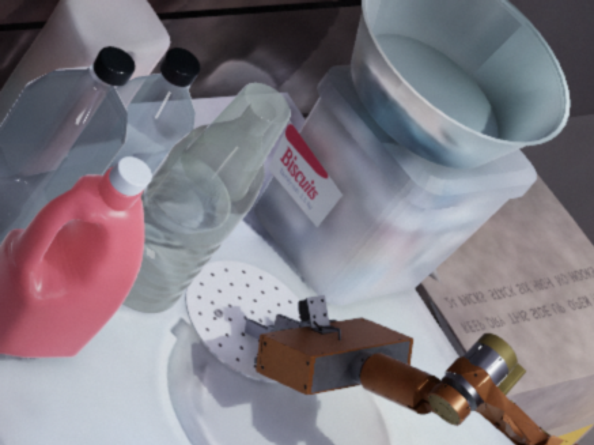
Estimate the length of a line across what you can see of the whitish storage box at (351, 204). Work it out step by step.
Physical size ≈ 24.9 cm
Edges: (272, 161), (448, 256)
Size in pixels = √((448 − 272)² + (256 − 161)²) = 200 px
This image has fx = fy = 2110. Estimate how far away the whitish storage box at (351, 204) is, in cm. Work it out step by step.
Distance from the camera = focal length × physical size ÷ size in pixels = 2110 × 24.9 ÷ 200 = 262.7 cm
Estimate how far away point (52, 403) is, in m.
2.160
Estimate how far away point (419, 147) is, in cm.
233.9
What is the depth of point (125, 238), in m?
2.077
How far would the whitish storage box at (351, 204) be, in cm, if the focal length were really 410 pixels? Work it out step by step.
Distance from the camera = focal length × physical size ÷ size in pixels = 410 × 24.9 ÷ 200 = 51.0 cm
